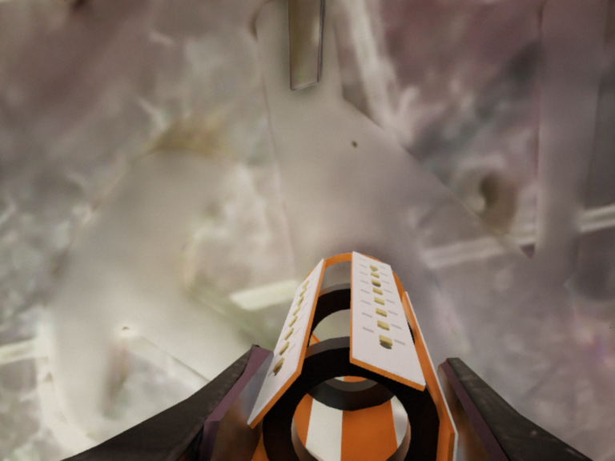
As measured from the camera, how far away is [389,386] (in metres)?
0.123

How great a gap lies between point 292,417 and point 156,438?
0.041 m

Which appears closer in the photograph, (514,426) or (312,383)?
(514,426)

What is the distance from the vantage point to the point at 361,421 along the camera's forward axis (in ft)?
0.553

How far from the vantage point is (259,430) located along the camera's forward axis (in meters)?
0.130

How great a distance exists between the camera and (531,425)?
0.317 ft

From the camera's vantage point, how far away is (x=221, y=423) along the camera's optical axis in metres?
0.093

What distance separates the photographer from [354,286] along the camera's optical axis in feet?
0.537

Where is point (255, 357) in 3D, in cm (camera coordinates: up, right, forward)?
(-2.7, -1.1, 13.2)

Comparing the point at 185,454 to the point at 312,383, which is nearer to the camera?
the point at 185,454

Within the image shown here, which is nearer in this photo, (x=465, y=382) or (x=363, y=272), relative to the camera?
(x=465, y=382)

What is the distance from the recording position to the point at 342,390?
176 millimetres

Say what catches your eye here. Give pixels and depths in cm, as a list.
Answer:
- brown flat strip (307,37): 22.4 cm

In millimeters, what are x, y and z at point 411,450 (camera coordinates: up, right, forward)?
(-44, 21, 124)

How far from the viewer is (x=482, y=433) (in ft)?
0.309

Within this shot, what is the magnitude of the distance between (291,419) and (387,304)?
45 millimetres

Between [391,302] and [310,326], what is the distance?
0.031 metres

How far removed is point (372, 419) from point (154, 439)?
91 mm
